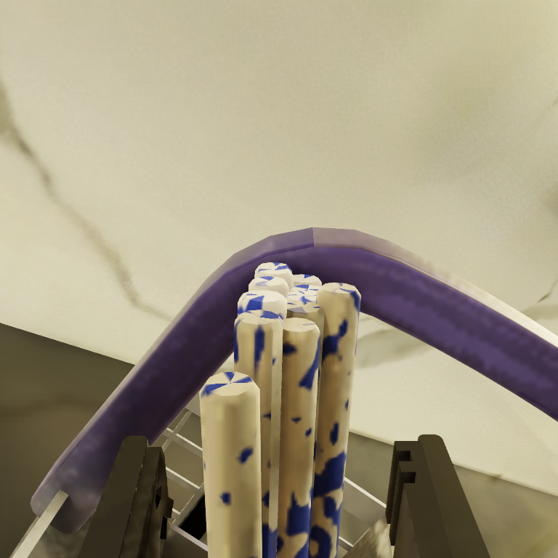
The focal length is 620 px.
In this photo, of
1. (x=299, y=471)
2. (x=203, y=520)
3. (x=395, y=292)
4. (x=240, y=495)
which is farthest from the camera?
(x=203, y=520)

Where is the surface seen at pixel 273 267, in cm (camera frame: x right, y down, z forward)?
(-0.1, -0.2, 11.6)

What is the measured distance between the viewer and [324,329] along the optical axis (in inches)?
3.92

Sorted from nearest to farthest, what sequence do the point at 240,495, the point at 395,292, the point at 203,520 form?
the point at 240,495
the point at 395,292
the point at 203,520

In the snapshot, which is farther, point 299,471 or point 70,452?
point 70,452

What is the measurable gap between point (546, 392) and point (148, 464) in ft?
0.27

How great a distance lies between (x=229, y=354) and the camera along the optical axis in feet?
0.43

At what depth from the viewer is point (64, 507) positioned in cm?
14.2

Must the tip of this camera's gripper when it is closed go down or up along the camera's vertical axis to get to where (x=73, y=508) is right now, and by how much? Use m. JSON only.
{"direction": "down", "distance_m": 0.022}

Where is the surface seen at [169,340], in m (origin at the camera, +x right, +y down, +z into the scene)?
(-0.023, 0.013, 0.131)

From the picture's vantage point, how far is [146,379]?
133 mm

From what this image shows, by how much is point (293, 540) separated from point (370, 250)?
5.6 cm

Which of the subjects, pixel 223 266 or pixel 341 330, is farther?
pixel 223 266

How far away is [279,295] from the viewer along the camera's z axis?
96 millimetres

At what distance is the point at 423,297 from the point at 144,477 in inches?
2.53

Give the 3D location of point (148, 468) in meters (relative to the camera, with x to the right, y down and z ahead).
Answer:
(-0.019, 0.027, 0.089)

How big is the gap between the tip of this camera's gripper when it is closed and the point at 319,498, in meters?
0.01

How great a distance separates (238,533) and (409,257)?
0.07 m

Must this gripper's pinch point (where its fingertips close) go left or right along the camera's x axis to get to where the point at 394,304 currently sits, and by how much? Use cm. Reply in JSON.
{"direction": "right", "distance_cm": 2.2}

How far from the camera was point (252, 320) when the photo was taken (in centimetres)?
8.6

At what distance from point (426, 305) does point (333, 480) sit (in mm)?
39

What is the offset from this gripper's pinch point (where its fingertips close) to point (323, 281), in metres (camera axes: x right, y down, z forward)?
(0.008, -0.030, 0.027)

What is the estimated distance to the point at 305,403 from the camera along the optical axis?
9.3 centimetres

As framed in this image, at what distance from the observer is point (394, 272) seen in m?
0.12

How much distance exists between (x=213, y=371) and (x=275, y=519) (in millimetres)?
43

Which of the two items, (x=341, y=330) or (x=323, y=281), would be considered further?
(x=323, y=281)

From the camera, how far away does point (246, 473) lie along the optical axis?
75mm
